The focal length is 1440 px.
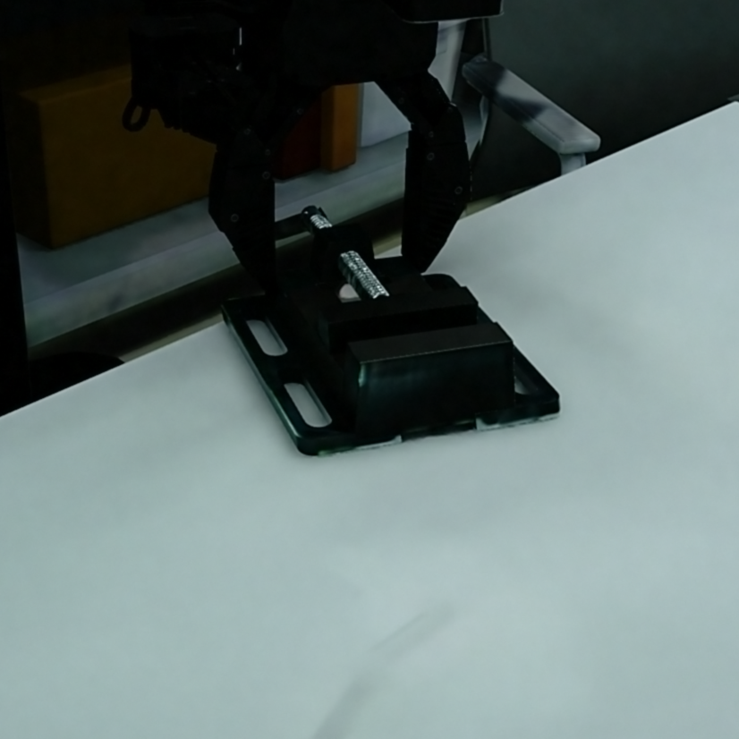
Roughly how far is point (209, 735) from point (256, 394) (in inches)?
9.59

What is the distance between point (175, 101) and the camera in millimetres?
1023

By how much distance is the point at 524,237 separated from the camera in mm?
904

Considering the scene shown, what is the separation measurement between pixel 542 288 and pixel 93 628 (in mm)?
380

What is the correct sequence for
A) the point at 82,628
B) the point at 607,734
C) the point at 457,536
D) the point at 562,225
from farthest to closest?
1. the point at 562,225
2. the point at 457,536
3. the point at 82,628
4. the point at 607,734

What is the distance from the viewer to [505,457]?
2.225ft

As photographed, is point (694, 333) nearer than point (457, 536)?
No

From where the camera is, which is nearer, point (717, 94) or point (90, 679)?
point (90, 679)

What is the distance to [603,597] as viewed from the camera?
0.59 m

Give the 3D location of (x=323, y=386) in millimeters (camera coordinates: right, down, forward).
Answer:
(-23, 9, 713)

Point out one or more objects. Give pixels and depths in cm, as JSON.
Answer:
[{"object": "bench vise", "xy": [363, 353], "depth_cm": 66.7}]

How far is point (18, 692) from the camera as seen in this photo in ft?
1.73

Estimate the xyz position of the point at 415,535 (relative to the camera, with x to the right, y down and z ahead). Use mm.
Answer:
(20, 72, 621)

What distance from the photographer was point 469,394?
68.8 cm

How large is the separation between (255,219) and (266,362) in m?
0.08

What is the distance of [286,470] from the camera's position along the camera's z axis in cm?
66.3

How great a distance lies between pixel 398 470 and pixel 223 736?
18.9 centimetres

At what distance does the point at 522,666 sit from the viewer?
0.55 metres
